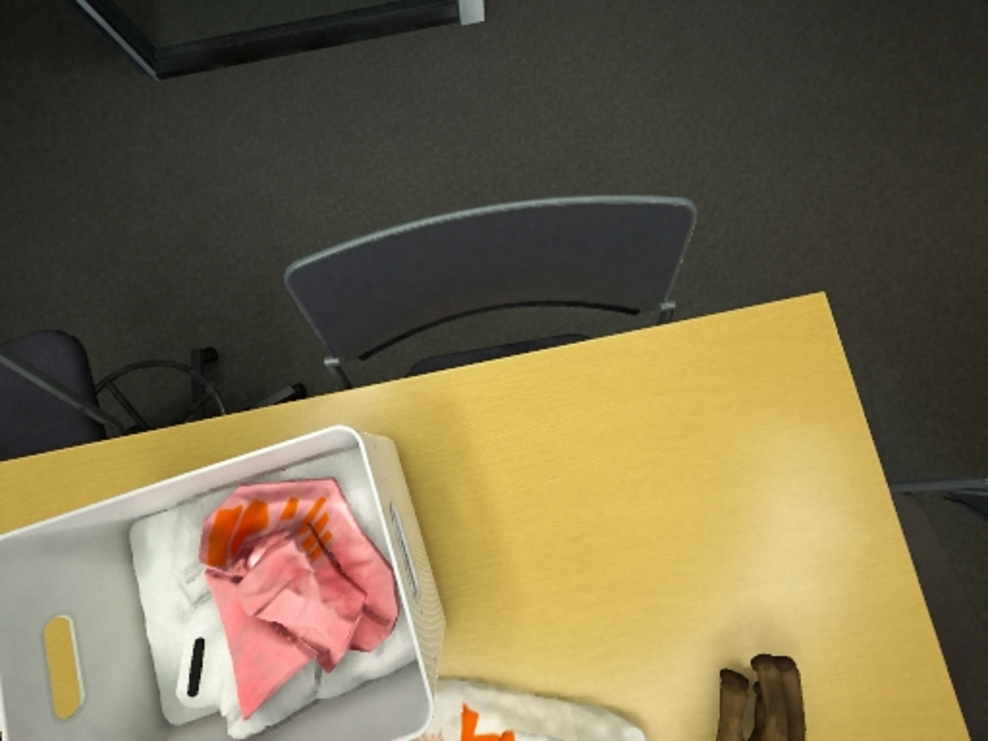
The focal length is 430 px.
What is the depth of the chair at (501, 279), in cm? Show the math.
Real span ~ 48.3 cm
Edges: (307, 320), (690, 240)
Apparent span = sqrt((690 - 307)**2 + (320 - 240)**2) = 391 px
Depth = focal length * real span / apparent span = 430 * 48.3 / 391 = 53.1 cm
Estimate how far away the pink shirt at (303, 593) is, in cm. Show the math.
Real span ~ 20.9 cm
Edges: (274, 482), (325, 671)
Apparent span = sqrt((325 - 274)**2 + (671 - 482)**2) = 196 px
Depth = focal length * real span / apparent span = 430 * 20.9 / 196 = 45.9 cm
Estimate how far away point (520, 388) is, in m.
0.584
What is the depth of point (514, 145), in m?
1.726
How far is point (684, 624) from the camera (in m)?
0.540
